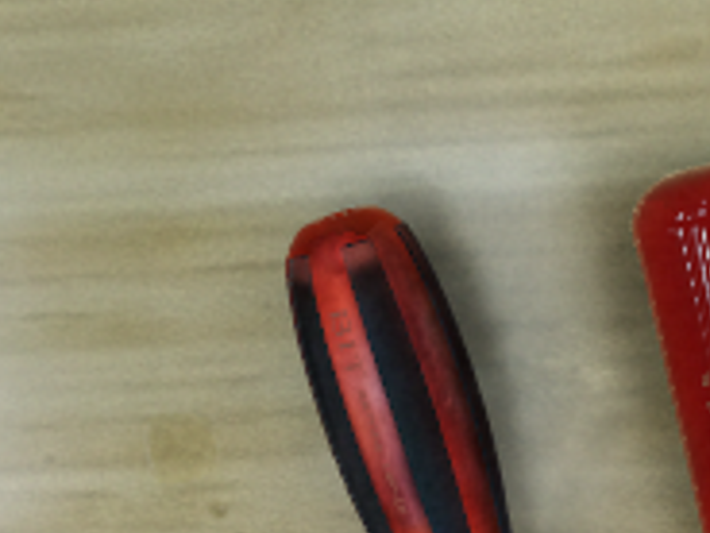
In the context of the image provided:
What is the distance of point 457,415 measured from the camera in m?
0.21

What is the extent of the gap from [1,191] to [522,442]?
0.388 ft

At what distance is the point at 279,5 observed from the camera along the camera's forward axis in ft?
0.77

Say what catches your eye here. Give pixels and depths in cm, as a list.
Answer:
- red screwdriver handle (349, 322): 21.0 cm

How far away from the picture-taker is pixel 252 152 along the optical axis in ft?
0.79

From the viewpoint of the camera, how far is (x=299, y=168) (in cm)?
24.0

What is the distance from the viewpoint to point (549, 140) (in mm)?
228

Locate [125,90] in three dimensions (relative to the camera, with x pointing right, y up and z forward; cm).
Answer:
(-4.4, 3.4, 24.5)

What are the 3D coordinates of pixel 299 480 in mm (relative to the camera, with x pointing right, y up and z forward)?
(-11, -46, 251)

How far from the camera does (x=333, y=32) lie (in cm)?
23.4

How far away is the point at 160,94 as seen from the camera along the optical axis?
0.24 metres

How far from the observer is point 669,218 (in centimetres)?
20.0

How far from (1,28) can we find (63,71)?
0.01 meters
